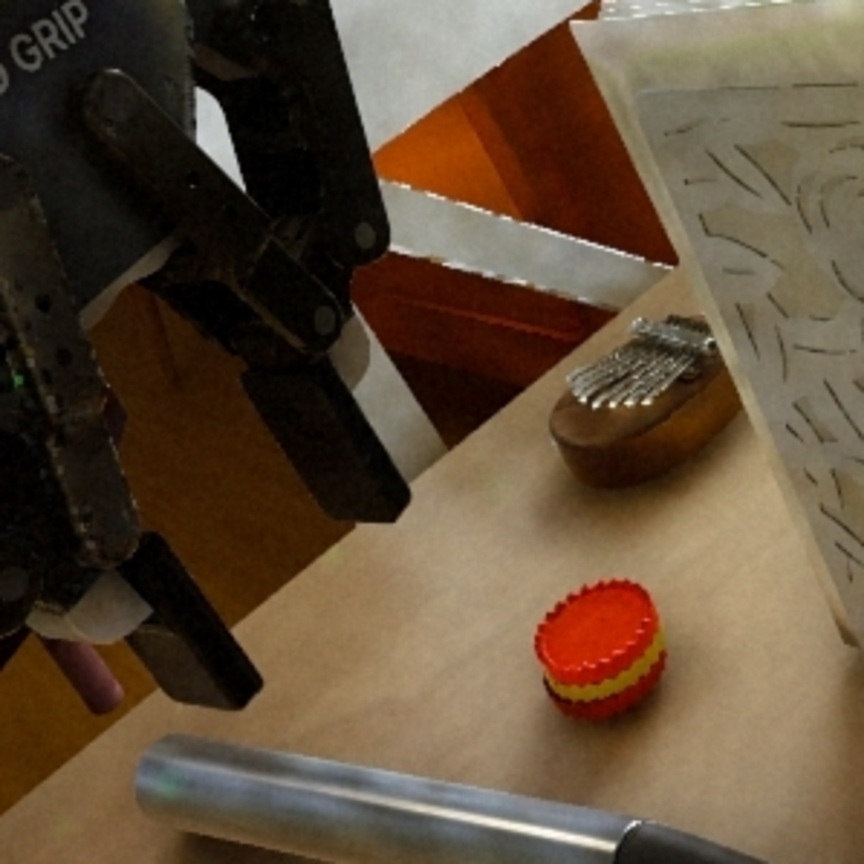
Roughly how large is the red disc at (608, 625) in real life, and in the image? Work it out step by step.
True span: about 3.1 cm
Opposite edges: (540, 660), (652, 604)
Span in the image = sqrt((652 - 540)^2 + (660 - 604)^2) = 125 px
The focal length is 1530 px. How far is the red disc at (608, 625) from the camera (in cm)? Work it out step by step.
Depth = focal length * true span / span in the image = 1530 * 3.1 / 125 = 37.9 cm
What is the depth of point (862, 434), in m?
0.307
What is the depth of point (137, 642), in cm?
26.8
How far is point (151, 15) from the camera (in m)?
0.259
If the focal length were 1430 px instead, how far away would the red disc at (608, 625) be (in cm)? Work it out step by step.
Depth = focal length * true span / span in the image = 1430 * 3.1 / 125 = 35.5 cm
